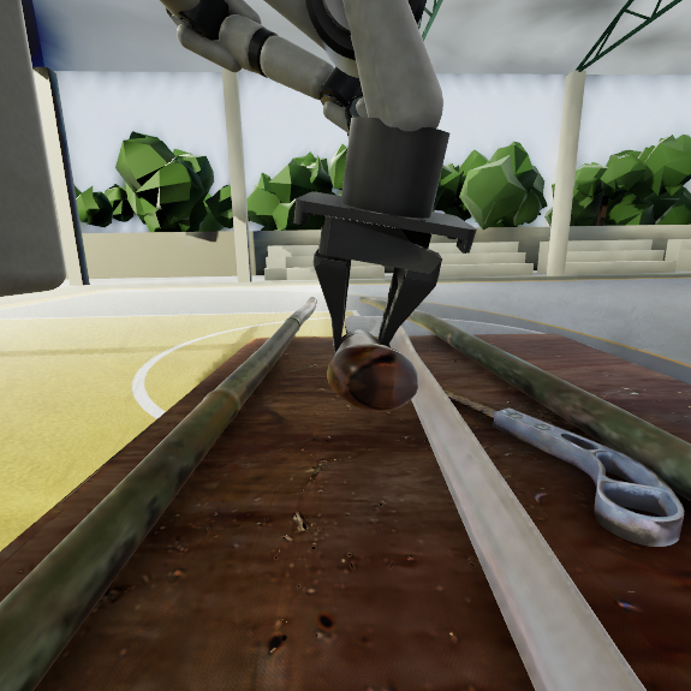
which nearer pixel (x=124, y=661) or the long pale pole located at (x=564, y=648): The long pale pole located at (x=564, y=648)
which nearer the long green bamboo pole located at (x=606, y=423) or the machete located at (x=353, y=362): The machete
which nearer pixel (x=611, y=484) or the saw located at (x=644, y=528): The saw located at (x=644, y=528)
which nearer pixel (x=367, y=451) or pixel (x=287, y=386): Pixel (x=367, y=451)
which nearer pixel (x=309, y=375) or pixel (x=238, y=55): Pixel (x=309, y=375)
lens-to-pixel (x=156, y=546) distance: 179 millimetres
